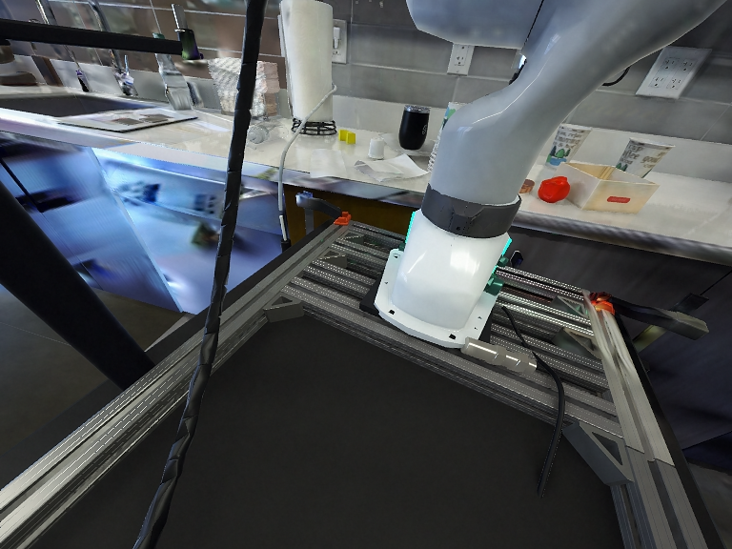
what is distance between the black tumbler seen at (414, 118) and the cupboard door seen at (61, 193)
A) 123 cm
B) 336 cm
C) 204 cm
A) 123 cm
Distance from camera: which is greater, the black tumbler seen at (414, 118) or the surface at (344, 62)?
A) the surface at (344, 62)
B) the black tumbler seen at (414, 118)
A) the surface at (344, 62)
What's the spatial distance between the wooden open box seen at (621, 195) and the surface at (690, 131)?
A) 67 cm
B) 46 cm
A) 67 cm
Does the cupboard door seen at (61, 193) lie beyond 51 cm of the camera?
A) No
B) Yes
B) Yes
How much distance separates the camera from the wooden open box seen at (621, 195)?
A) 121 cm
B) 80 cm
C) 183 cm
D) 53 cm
D) 53 cm
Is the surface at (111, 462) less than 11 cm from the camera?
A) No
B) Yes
A) No
